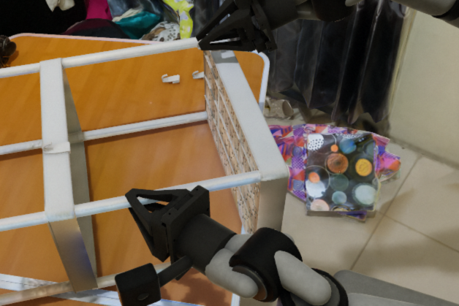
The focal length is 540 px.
Edge to edge, how wide is the circle patterned bag at (354, 163)?
0.22 metres
what depth is the yellow patterned strip at (175, 0) at
2.10 metres
